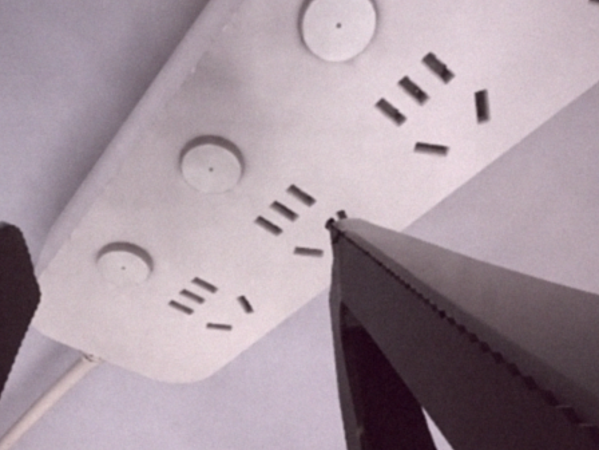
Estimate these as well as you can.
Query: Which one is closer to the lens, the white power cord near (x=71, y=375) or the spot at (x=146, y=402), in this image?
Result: white power cord near (x=71, y=375)
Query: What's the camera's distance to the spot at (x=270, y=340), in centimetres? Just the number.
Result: 21
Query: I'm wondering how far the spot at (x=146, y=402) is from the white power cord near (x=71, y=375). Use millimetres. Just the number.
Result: 62
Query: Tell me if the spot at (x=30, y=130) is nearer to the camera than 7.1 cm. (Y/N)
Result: N
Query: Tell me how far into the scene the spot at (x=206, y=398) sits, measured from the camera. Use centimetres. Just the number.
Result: 24
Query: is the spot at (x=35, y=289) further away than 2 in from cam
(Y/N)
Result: Y
